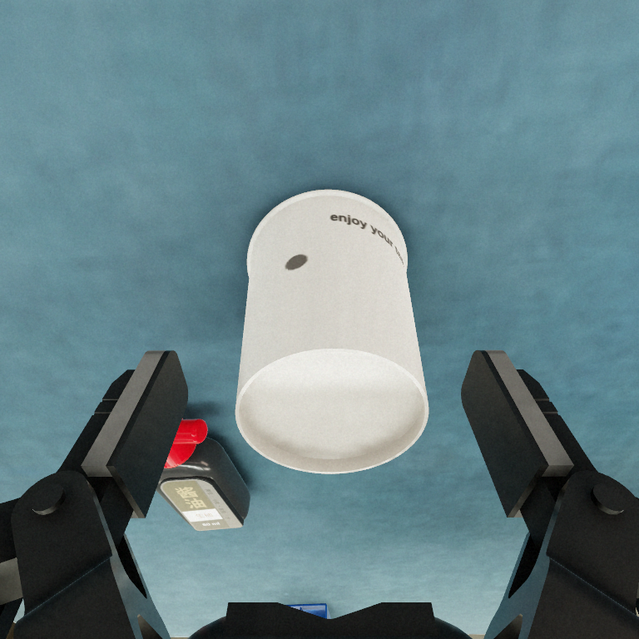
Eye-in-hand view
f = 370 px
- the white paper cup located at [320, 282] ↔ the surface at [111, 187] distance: 10.7 centimetres
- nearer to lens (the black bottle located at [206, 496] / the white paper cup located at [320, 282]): the white paper cup
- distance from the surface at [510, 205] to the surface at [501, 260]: 2.6 centimetres
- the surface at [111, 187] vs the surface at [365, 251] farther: the surface at [111, 187]
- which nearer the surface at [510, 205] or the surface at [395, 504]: the surface at [510, 205]
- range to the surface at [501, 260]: 17.0 centimetres
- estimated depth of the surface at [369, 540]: 34.3 centimetres
